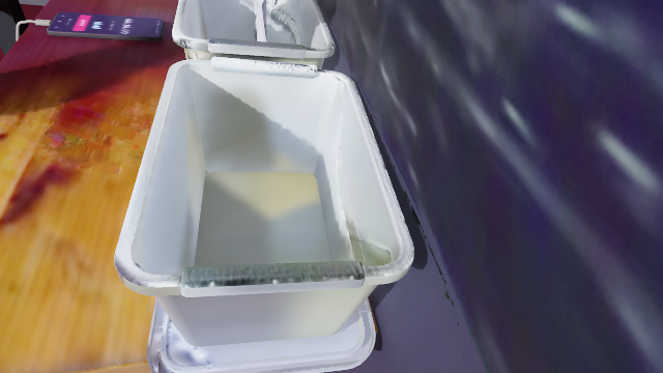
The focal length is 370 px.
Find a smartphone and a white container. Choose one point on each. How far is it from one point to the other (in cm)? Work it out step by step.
Smartphone: pixel (63, 27), depth ≈ 57.0 cm
White container: pixel (230, 248), depth ≈ 34.6 cm
Gap in the image plane ≈ 44.2 cm
Depth gap = 57.0 - 34.6 = 22.4 cm
Distance = sqrt(gap in the image plane^2 + depth gap^2) = sqrt(44.2^2 + 22.4^2) = 49.6 cm
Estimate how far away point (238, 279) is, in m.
0.190
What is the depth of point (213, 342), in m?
0.276
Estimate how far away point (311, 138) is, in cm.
40.5
